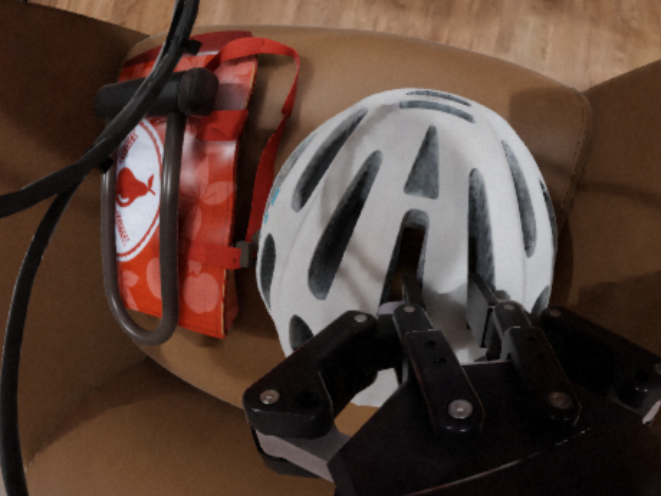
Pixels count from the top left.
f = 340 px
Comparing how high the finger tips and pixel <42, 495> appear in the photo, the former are higher.
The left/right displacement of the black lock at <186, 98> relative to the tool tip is 7 inches left.
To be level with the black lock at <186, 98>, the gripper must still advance 4 inches.
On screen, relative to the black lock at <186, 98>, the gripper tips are lower.
